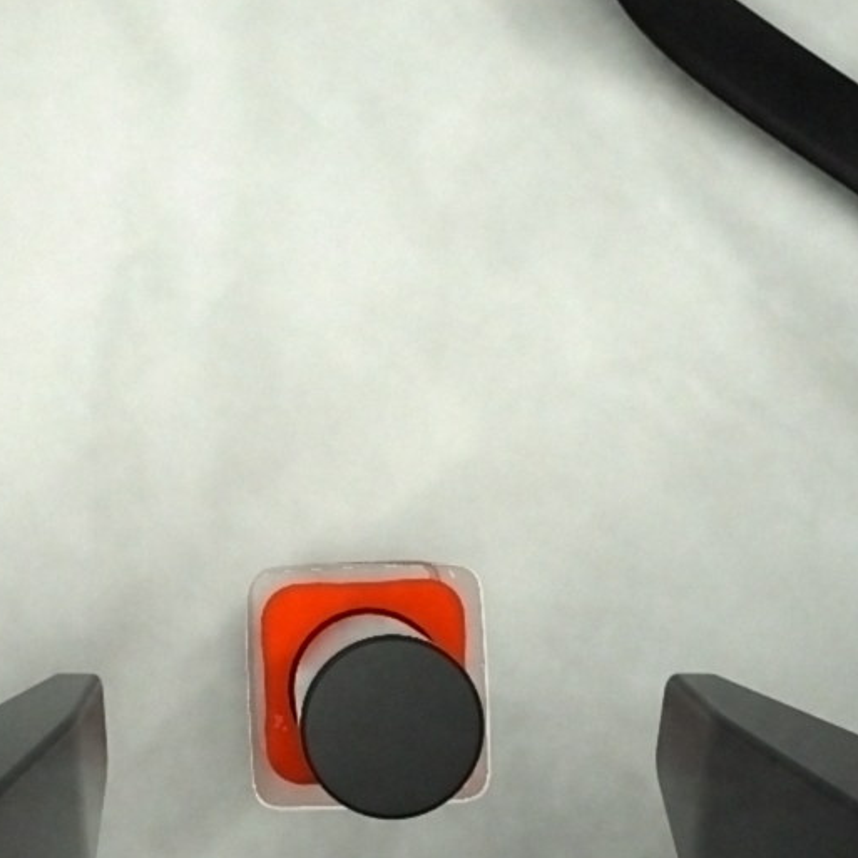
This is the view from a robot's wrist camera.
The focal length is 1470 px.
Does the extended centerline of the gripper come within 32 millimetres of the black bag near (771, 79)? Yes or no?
No.
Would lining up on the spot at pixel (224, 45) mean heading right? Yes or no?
No.
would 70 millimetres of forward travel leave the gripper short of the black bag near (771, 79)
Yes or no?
Yes.
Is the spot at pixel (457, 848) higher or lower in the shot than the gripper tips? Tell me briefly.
The spot at pixel (457, 848) is lower in the shot.
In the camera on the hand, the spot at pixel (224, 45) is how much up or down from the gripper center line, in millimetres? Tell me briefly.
Just 38 millimetres up.
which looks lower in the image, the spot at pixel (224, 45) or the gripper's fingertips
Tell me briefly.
The gripper's fingertips are lower in the image.
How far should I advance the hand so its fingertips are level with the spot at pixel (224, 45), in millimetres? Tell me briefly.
110 millimetres along the approach axis.
